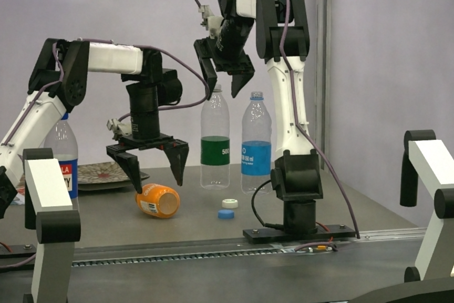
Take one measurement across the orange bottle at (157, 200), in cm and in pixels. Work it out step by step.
True size ~ 6.2 cm
Edges: (154, 215), (162, 185)
Size in the image = sqrt((162 - 154)**2 + (215 - 185)**2) = 31 px
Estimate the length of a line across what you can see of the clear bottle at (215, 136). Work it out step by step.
True size ~ 6.2 cm
Edges: (200, 136), (229, 136)
Size in the image = 229 - 200 = 29 px
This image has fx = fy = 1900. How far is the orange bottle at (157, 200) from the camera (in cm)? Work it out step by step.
Depth = focal length * true size / size in the image = 1900 * 6.2 / 31 = 380.0 cm
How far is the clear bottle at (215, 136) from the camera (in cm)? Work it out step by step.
Depth = focal length * true size / size in the image = 1900 * 6.2 / 29 = 406.2 cm
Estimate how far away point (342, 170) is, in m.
4.361
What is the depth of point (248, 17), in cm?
392.4
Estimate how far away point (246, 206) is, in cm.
392.6
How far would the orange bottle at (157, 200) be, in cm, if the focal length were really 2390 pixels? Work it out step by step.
Depth = focal length * true size / size in the image = 2390 * 6.2 / 31 = 478.0 cm
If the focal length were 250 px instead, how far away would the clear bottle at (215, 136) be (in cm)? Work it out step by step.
Depth = focal length * true size / size in the image = 250 * 6.2 / 29 = 53.4 cm
